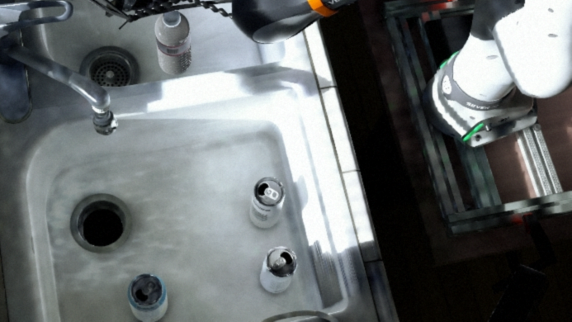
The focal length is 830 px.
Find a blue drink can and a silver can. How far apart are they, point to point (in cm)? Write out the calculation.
Blue drink can: pixel (153, 300), depth ≈ 139.9 cm
Silver can: pixel (277, 281), depth ≈ 141.8 cm
Offset across the image ≈ 21.2 cm
Depth offset = 141.8 − 139.9 = 1.9 cm
Total distance = √(offset across the image² + depth offset²) = √(21.2² + 1.9²) = 21.3 cm
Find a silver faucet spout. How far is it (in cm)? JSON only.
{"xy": [97, 95], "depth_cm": 118.0}
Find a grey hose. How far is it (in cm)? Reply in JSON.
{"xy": [328, 318], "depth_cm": 128.5}
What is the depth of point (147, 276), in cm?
141.5
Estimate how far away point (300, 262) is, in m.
1.558
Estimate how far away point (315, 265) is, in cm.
149.5
